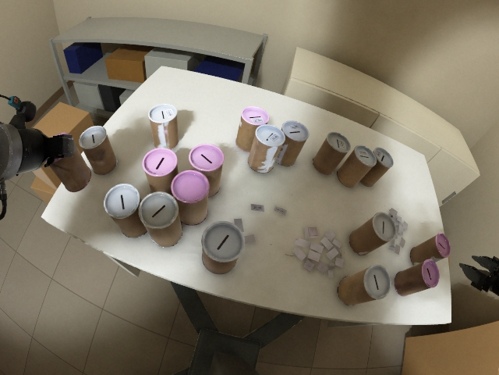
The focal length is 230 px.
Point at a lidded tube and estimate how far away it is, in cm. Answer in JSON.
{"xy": [328, 158], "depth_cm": 59.0}
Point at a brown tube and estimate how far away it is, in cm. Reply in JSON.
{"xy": [164, 234], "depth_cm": 39.4}
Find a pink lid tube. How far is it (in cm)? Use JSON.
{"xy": [405, 286], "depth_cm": 45.0}
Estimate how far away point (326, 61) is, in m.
1.16
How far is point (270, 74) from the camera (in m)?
1.44
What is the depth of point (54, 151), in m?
0.26
